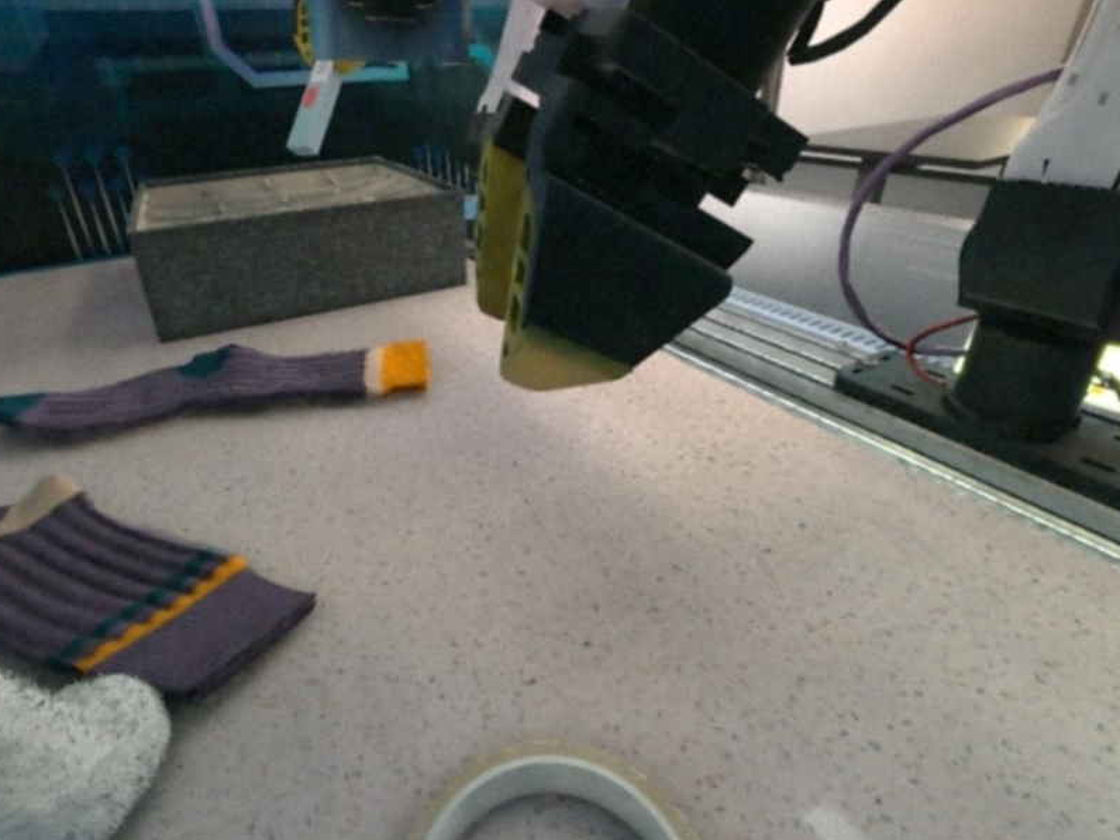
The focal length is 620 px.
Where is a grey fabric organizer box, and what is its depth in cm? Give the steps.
Pixel: (243, 219)
Edge pixels: (136, 265), (464, 204)
Apparent size = sqrt((464 - 136)^2 + (265 - 204)^2) = 334 px
Actual size ≈ 31.6 cm
Depth = focal length * actual size / apparent size = 620 * 31.6 / 334 = 58.7 cm
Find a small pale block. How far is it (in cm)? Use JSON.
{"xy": [314, 100], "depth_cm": 55.3}
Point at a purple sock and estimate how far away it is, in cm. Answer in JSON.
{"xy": [316, 377], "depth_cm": 49.1}
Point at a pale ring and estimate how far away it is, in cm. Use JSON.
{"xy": [505, 768], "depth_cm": 20.8}
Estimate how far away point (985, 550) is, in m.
0.312
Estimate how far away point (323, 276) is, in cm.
62.9
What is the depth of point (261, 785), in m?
0.225
